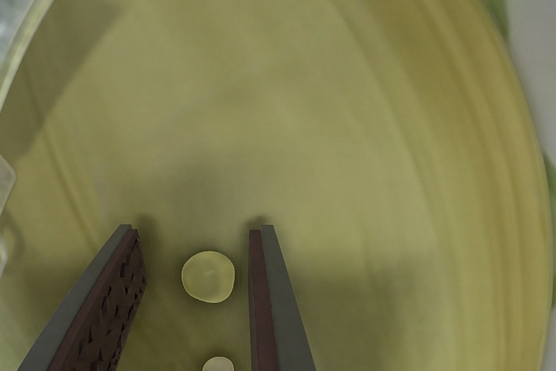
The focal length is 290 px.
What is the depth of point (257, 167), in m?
0.089
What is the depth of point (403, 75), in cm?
8.5
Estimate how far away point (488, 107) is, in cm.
8.6
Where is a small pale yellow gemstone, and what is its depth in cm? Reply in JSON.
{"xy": [215, 284], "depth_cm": 8.6}
